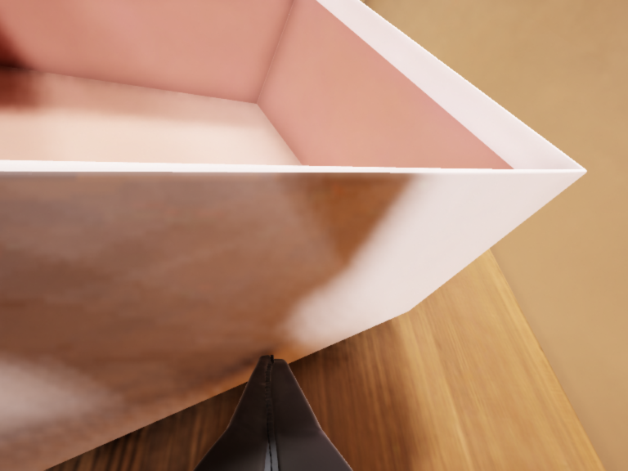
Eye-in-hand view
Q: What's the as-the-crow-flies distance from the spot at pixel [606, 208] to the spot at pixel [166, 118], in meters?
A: The distance is about 0.272 m.
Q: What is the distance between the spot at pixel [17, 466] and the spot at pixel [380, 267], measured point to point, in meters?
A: ~0.087 m
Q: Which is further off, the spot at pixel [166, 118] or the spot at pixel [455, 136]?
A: It would be the spot at pixel [166, 118].
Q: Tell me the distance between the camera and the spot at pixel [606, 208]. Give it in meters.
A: It's roughly 0.219 m from the lens.
